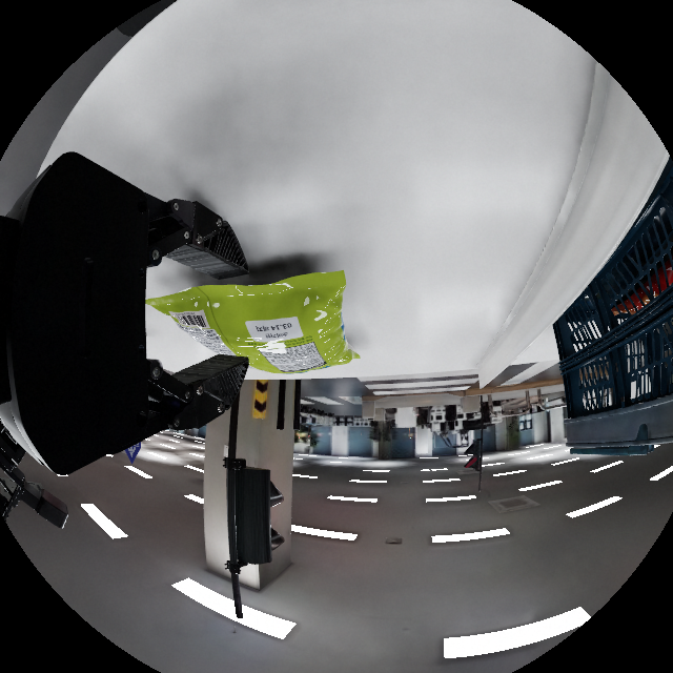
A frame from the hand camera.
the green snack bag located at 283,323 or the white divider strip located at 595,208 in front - the white divider strip
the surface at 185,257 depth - 12.6 centimeters
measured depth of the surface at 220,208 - 13.5 centimeters
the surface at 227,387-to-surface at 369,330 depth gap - 16.5 centimeters
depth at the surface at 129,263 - 6.1 centimeters
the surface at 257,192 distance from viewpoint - 12.6 centimeters
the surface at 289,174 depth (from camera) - 11.5 centimeters
